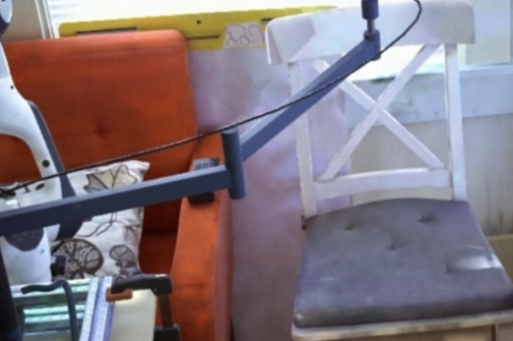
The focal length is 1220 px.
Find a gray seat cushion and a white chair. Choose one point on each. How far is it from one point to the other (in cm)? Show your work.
Gray seat cushion: at (391, 245), depth ≈ 254.6 cm
White chair: at (449, 24), depth ≈ 255.0 cm
Difference in the image plane ≈ 47.8 cm
Depth difference = 255.0 − 254.6 = 0.4 cm
Straight-line distance = √(difference in the image plane² + depth difference²) = √(47.8² + 0.4²) = 47.8 cm
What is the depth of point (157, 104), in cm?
263.8
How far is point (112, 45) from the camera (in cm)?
266.3
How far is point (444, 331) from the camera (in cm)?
239.8
